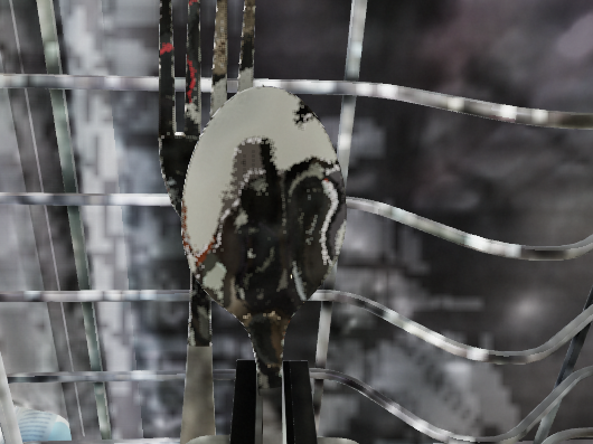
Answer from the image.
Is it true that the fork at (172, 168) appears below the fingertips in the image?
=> no
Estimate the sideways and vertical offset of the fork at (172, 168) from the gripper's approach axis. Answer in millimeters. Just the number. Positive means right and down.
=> (-24, -59)
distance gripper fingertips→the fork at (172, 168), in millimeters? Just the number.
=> 66
